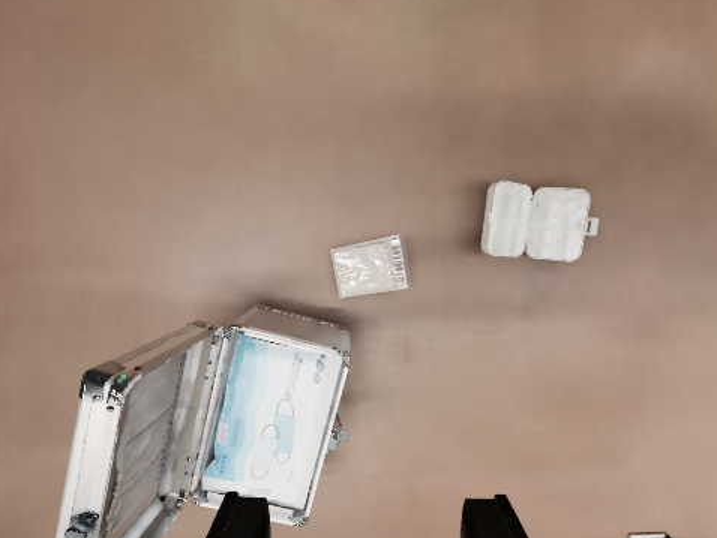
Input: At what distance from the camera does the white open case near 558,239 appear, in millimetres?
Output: Looks like 502 mm.
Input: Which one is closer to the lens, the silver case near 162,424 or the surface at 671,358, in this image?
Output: Closer: the silver case near 162,424
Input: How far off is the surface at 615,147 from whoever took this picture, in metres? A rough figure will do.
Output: Close to 0.51 m.
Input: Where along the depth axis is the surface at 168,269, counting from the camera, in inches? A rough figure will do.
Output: The surface at 168,269 sits about 20 in away.
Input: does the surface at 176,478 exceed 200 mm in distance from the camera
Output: Yep.
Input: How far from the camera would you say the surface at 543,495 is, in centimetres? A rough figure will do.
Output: The depth is 58 cm.
